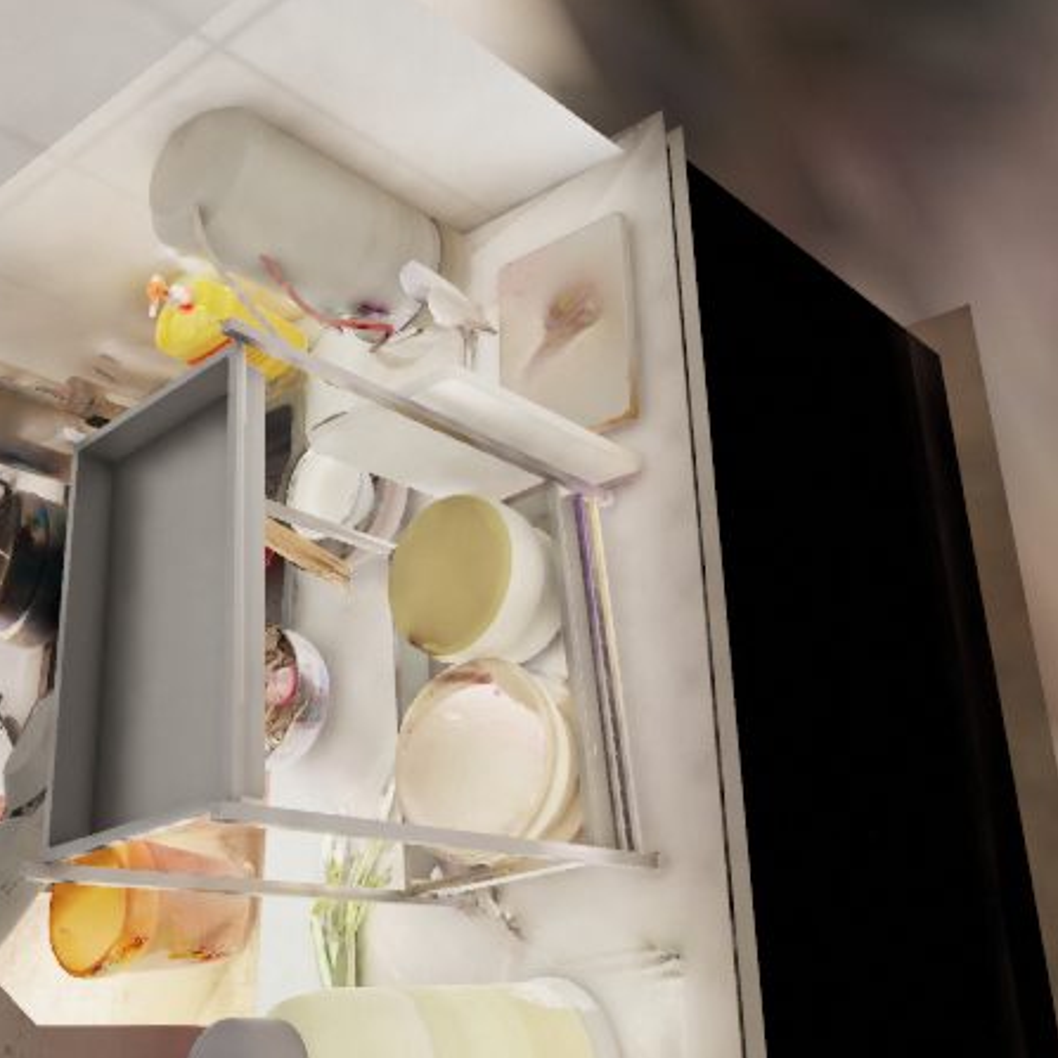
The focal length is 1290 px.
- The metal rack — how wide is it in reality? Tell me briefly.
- Looks like 0.53 m.
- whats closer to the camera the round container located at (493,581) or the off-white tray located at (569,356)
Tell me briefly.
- That would be the round container.
